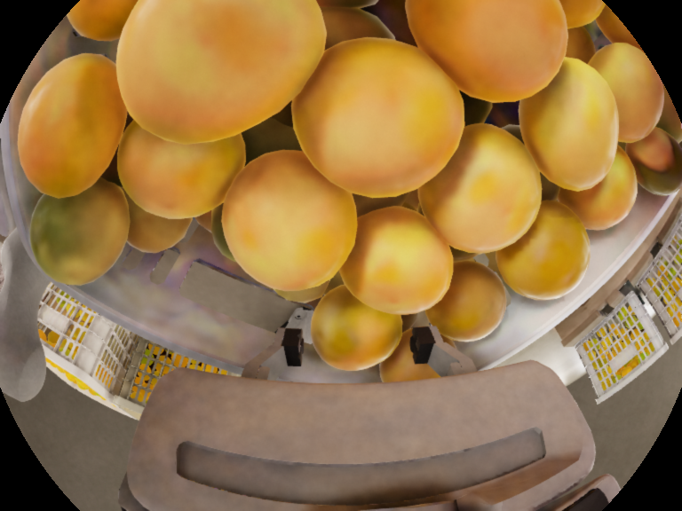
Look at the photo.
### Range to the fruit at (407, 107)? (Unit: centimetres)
The fruit at (407, 107) sits about 6.0 cm away.

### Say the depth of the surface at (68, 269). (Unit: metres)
I'd say 0.070 m.

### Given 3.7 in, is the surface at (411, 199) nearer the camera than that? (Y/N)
N

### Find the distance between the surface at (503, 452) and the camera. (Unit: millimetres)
It's roughly 61 mm from the lens.

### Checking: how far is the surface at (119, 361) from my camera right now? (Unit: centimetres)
48.1 cm, roughly.

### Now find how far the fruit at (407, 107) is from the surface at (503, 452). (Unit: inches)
My estimate is 4.9 in.

